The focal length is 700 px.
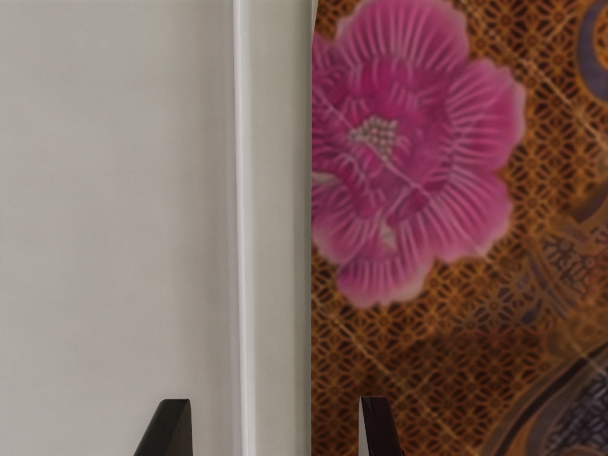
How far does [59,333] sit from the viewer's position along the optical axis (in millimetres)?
196

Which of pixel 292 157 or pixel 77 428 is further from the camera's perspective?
pixel 77 428

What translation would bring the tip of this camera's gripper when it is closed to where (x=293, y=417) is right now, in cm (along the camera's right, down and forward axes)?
(0.4, 0.3, 2.6)

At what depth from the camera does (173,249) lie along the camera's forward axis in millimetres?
191

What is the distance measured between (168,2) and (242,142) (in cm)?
4.0

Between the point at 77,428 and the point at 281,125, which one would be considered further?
the point at 77,428

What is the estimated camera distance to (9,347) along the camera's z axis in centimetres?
19.7

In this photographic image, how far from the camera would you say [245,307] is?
0.185m

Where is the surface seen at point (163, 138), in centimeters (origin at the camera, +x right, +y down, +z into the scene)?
(-3.7, -2.4, 18.5)

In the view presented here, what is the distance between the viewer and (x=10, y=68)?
0.596 ft

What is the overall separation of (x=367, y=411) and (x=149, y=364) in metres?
0.075

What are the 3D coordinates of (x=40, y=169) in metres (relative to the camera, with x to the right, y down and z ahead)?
(-0.070, -0.016, 0.187)

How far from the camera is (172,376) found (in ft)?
0.651

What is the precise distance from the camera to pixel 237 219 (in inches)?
7.36

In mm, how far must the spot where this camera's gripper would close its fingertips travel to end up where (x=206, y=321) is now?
44

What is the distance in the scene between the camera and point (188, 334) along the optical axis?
0.642 ft

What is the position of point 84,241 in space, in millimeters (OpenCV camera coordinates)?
(-60, 4, 191)

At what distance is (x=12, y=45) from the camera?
0.592 ft

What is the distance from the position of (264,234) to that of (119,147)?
0.149 feet

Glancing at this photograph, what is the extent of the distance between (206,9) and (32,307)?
0.309ft

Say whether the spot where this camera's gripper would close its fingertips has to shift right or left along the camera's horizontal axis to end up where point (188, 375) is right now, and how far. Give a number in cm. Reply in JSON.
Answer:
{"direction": "left", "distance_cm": 2.6}
